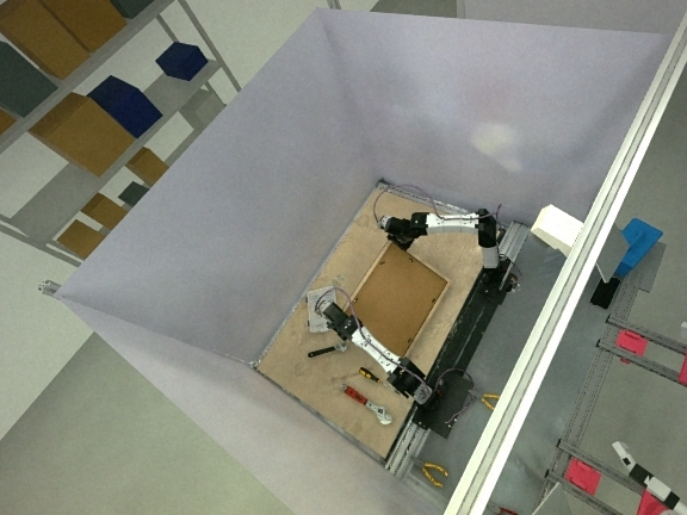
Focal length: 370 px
Input: Compare the depth of the red handled adjustable wrench at (353, 393) and the spot at pixel (592, 125); which is closer to the camera?
Output: The spot at pixel (592, 125) is closer.
Input: Compare the depth of the spot at pixel (323, 358) and the spot at pixel (468, 442); which is closer to the camera?
Output: The spot at pixel (468, 442) is closer.
Input: Compare the depth of the phone at (602, 290) and the spot at pixel (571, 140); which is closer to the camera?
Output: The spot at pixel (571, 140) is closer.
Input: Compare the depth of the spot at pixel (444, 38) and the spot at pixel (402, 113); which is closer to the camera?
Output: The spot at pixel (444, 38) is closer.
Input: Work out how far the red handled adjustable wrench at (353, 393) is from the spot at pixel (323, 358).
Output: Somewhere around 0.22 meters.
Input: From this vantage point, how far off is the spot at pixel (332, 163)?
Output: It's about 1.66 meters away.
Input: For the log: distance between the spot at pixel (402, 113) and the spot at pixel (592, 125)?
Output: About 0.69 meters apart.
